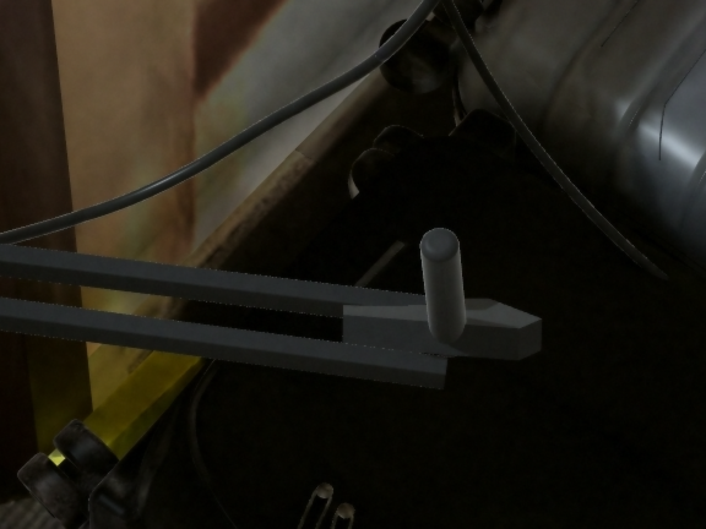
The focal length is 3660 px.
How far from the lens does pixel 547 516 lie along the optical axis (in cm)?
212.3

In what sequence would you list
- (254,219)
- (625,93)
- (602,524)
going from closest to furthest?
(602,524), (625,93), (254,219)

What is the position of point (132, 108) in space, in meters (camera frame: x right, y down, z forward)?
(-0.140, -0.099, 2.319)

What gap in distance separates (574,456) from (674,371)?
0.277 feet

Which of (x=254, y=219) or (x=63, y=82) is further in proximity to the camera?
(x=254, y=219)

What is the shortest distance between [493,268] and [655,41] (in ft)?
0.753

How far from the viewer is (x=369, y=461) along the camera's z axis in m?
2.147

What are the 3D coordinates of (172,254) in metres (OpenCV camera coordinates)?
(-0.123, -0.007, 2.495)

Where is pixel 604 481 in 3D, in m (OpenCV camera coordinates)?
(0.147, 0.127, 2.134)

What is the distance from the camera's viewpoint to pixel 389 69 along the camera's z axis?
240.2 cm

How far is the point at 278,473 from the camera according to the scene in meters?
2.154

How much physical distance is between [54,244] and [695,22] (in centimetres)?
44.6

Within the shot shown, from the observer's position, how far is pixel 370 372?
3.809 feet

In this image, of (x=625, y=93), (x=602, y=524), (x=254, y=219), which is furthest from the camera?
(x=254, y=219)

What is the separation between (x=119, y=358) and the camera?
2474 millimetres

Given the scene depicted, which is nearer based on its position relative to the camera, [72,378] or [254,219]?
[72,378]

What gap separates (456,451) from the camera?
214.7cm

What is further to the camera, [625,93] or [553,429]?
[625,93]

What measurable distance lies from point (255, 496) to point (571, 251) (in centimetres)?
24.6

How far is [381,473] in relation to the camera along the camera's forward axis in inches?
84.34

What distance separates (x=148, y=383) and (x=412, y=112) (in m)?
0.316

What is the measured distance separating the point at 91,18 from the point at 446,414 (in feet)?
1.055

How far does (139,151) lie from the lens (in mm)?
2361
